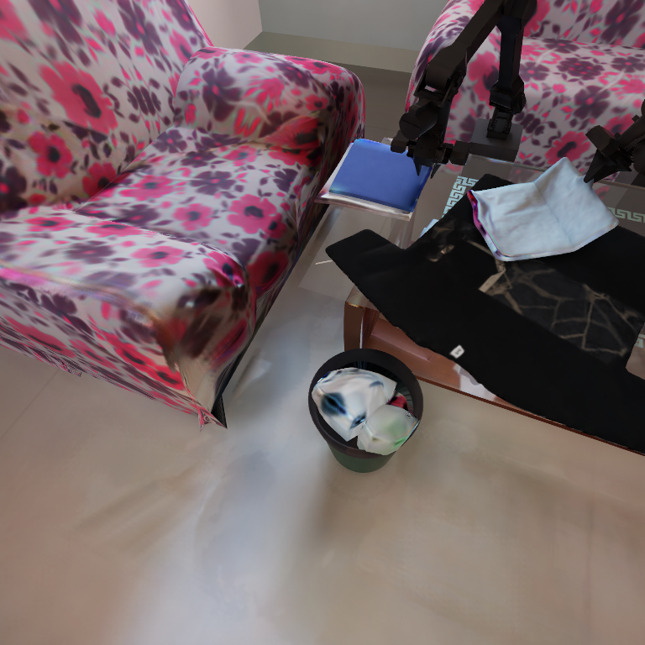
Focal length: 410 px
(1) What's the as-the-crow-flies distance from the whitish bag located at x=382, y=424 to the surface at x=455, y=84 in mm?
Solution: 731
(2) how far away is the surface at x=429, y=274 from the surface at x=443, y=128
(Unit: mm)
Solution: 338
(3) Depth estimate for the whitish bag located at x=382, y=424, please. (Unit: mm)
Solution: 900
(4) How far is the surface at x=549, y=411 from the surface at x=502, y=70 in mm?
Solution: 876
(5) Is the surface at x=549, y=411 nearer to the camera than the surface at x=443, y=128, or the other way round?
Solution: surface at x=549, y=411
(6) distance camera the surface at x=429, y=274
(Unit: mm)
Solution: 940
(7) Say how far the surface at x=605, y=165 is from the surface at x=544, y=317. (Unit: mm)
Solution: 362
